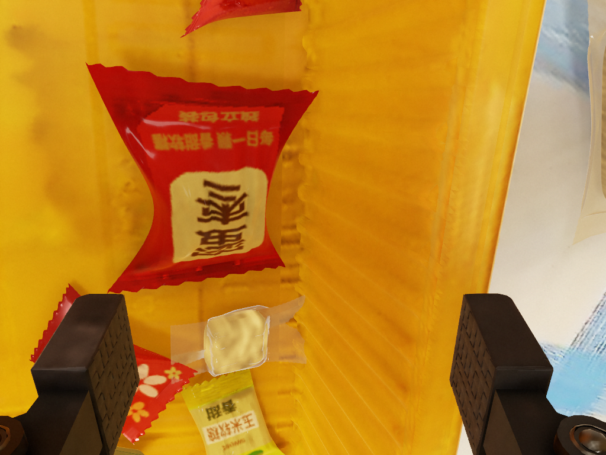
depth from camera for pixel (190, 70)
15.8 centimetres
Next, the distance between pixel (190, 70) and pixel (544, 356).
12.1 centimetres
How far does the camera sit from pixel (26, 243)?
16.9 centimetres
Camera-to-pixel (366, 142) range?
14.5 centimetres
